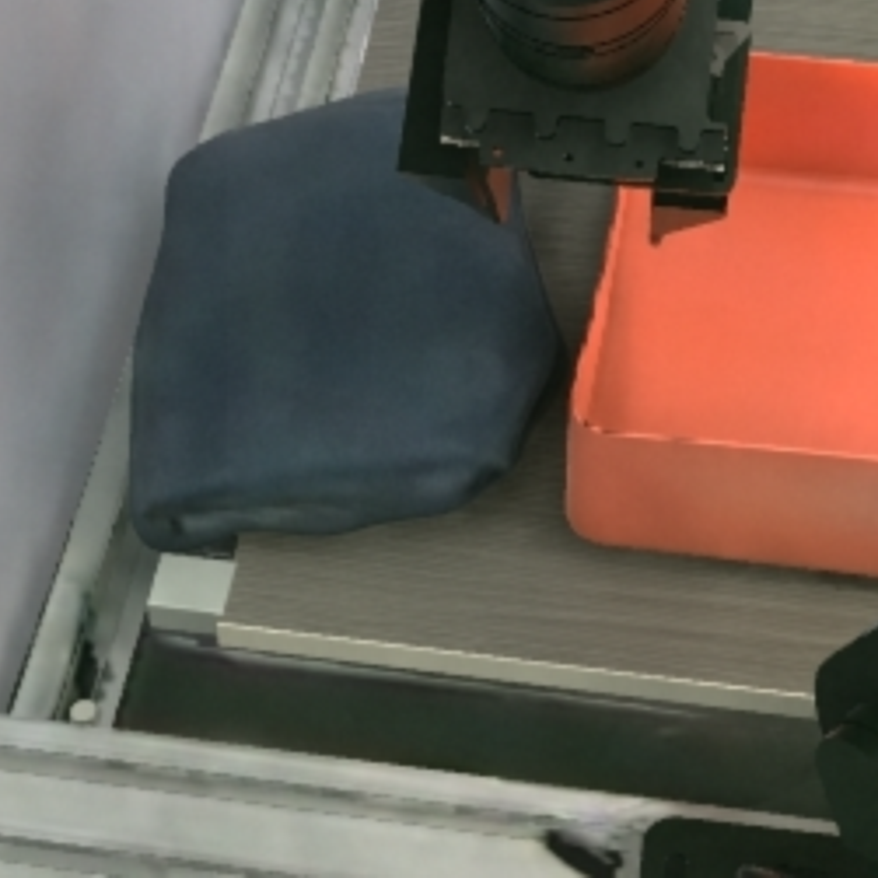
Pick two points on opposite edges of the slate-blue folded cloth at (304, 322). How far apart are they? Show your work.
True size ~ 14.4 cm
Edges: (133, 355), (543, 276)
Apparent size = sqrt((543 - 133)**2 + (355 - 276)**2) = 418 px
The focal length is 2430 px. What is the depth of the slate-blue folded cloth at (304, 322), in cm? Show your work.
Distance = focal length * true size / apparent size = 2430 * 14.4 / 418 = 83.7 cm
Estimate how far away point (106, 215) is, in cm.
88.6
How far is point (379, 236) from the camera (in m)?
0.84
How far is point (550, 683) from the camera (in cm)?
75.7
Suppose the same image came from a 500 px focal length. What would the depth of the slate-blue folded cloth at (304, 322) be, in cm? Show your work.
Distance = focal length * true size / apparent size = 500 * 14.4 / 418 = 17.2 cm
